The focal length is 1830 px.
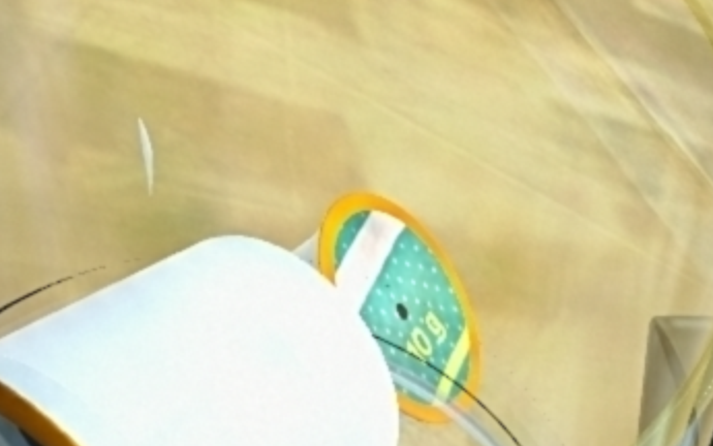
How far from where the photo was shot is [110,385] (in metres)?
0.180

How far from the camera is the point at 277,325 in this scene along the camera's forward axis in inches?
7.68

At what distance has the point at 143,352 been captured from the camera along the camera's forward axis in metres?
0.185

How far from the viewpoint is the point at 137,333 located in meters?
0.187
